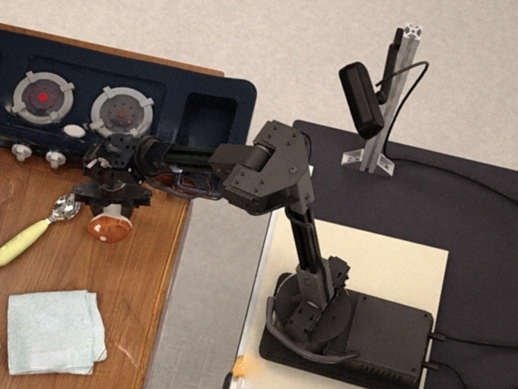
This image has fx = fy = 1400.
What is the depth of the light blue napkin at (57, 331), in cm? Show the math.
Actual size ≈ 12.4 cm
Endpoints: (7, 332), (104, 331)
Size in pixels = sqrt((104 - 7)^2 + (332 - 331)^2) = 97 px
Depth = focal length * actual size / size in pixels = 1400 * 12.4 / 97 = 179.0 cm
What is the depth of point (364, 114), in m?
1.545
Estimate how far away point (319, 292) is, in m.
1.649
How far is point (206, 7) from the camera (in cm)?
284.3
